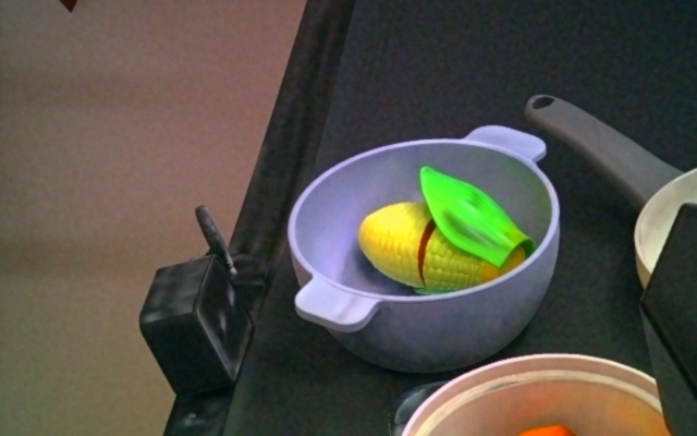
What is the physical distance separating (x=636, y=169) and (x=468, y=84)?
15.1 cm

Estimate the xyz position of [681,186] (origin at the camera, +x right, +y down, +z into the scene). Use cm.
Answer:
(15.0, -1.4, 127.5)

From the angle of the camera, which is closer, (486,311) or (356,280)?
(486,311)

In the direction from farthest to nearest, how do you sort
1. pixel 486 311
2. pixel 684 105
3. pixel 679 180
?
pixel 684 105 > pixel 679 180 > pixel 486 311

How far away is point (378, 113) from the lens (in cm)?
139.5

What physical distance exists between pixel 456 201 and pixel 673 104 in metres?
0.187

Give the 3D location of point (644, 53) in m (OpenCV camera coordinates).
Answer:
(0.148, -0.082, 1.416)

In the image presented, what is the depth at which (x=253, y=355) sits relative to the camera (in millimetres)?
1251

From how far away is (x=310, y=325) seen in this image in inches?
49.82

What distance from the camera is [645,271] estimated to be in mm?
1226

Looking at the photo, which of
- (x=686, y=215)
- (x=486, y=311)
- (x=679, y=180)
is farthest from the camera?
(x=679, y=180)

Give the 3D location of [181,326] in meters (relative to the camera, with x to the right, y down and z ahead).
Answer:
(-0.071, 0.046, 1.200)

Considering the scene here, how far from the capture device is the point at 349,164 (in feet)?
4.164

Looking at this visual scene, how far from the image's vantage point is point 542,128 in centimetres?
131.2

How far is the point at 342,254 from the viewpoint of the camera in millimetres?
1279

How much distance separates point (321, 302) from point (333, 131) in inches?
8.27

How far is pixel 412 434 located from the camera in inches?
43.71

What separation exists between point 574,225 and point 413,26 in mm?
194

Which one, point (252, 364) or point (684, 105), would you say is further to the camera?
point (684, 105)

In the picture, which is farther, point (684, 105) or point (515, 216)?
point (684, 105)

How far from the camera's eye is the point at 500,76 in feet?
4.631

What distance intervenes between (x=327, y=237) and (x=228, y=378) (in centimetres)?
9.5

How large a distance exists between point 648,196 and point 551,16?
0.671 feet
